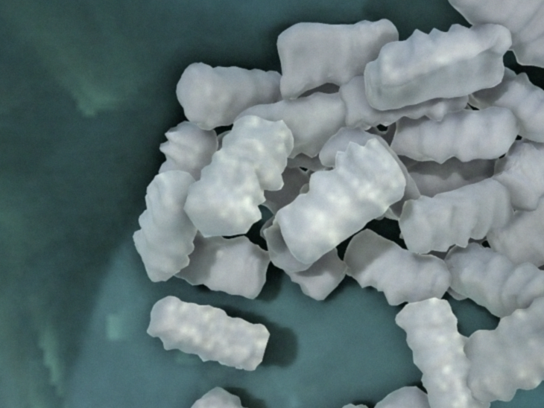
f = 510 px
Q1. Between the surface at (273, 290) and the surface at (508, 185), what's closest to the camera?
A: the surface at (273, 290)
B: the surface at (508, 185)
A1. B

Q2. Give me the range from the camera to the surface at (230, 394).
A: 339 millimetres
B: 199 millimetres
C: 580 millimetres
D: 116 millimetres
A2. D

Q3. how far away is the surface at (183, 78) from the camera in this shot
A: 156 millimetres
B: 63 millimetres
C: 99 millimetres
A3. C

Q4. Is the gap between the camera and the surface at (237, 29) smaller than 200 millimetres?
A: Yes
B: No
A4. A

Q5. how far the surface at (103, 268) from the surface at (183, 78)
A: 47 millimetres
B: 24 millimetres
A5. A

Q6. Let me know the depth of the surface at (276, 231).
A: 150 millimetres
B: 101 millimetres
A6. B

Q7. The surface at (103, 268): less than 300 millimetres from camera?
A: Yes
B: No
A7. A

